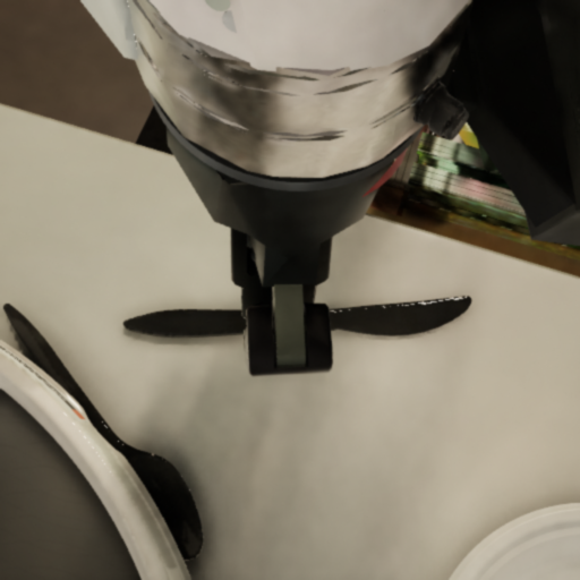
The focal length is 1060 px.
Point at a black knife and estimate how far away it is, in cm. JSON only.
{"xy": [429, 315], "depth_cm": 49.1}
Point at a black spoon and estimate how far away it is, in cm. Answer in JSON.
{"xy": [167, 493], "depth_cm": 45.3}
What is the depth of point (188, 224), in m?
0.506
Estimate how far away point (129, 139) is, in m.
1.511
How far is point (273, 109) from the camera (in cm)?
23.6
